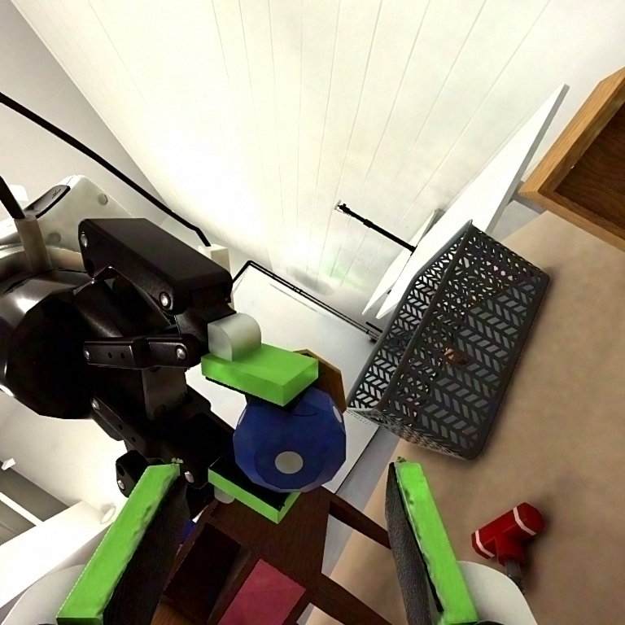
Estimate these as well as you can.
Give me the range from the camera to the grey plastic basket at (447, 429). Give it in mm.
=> About 374 mm.
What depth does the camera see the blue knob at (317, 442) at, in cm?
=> That's 10.3 cm.
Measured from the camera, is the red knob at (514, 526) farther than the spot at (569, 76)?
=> Nope.
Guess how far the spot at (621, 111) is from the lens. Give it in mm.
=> Maybe 261 mm.
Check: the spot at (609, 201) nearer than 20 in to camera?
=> Yep.
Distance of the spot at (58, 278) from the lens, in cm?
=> Looks like 16.0 cm.
